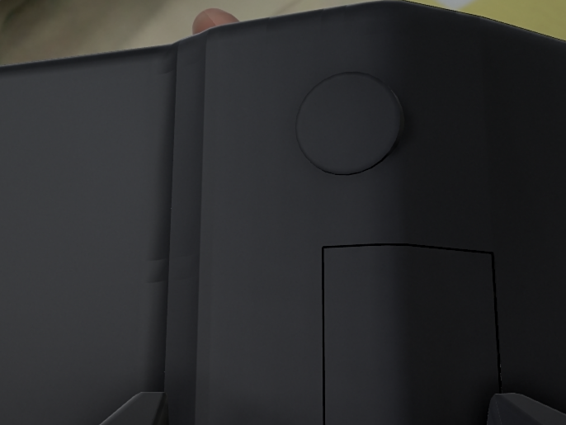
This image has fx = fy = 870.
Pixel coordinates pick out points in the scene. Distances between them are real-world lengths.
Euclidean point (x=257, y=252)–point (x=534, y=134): 3.7 centimeters.
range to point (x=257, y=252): 9.9 centimeters.
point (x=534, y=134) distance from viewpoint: 10.6 centimeters.
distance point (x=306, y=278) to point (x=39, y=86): 4.8 centimeters.
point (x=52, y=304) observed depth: 10.9 centimeters.
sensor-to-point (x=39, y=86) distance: 11.7 centimeters.
